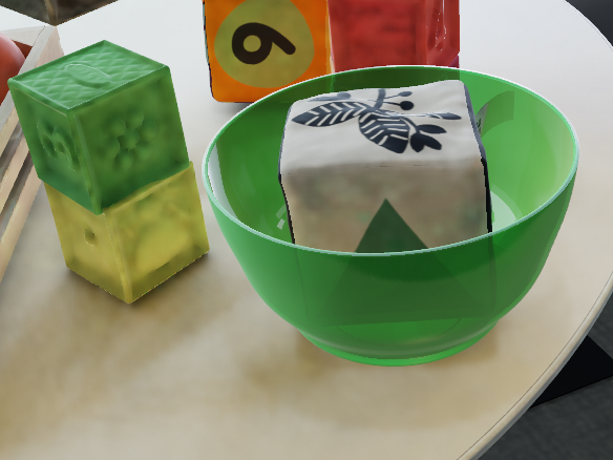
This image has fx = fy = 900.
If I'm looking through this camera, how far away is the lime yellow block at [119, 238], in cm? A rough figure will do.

42

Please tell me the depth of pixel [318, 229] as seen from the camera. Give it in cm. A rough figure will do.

35

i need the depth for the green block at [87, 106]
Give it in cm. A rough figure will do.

38

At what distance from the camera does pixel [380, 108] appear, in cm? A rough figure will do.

37

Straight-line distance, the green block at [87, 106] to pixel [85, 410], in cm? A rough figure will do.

13

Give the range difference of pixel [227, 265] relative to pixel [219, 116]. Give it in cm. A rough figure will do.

-14

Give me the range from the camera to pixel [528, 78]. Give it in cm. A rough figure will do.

59

